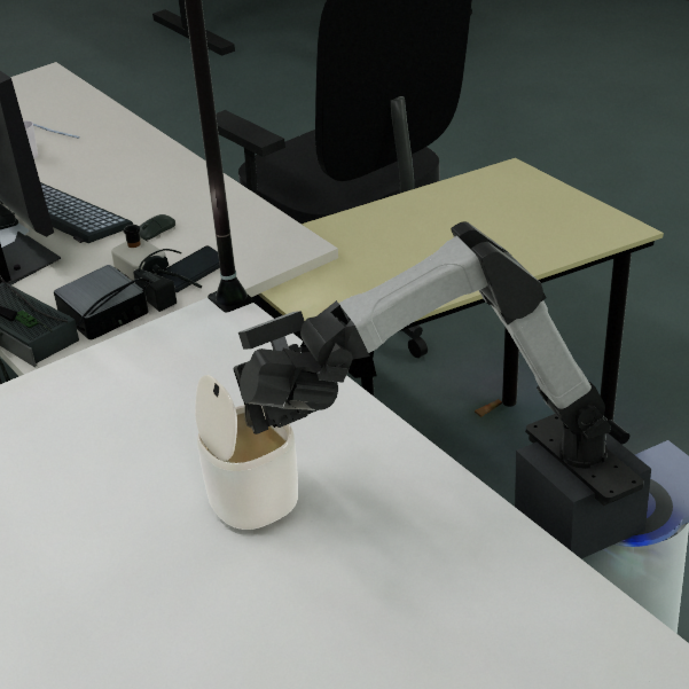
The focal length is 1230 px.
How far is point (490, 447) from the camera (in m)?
3.07
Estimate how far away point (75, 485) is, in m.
1.97
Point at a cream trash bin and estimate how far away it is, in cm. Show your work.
Position in the image: (266, 477)
Endpoints: (199, 454), (295, 446)
Size in pixels = √((295 − 199)² + (454 − 446)²) = 96 px
Real size ≈ 13.9 cm
Distance = focal length × real size ÷ size in pixels = 1230 × 13.9 ÷ 96 = 178.1 cm
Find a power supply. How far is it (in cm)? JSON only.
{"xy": [38, 342], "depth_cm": 231.1}
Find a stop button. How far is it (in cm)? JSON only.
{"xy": [125, 263], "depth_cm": 252.3}
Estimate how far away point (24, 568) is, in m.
1.82
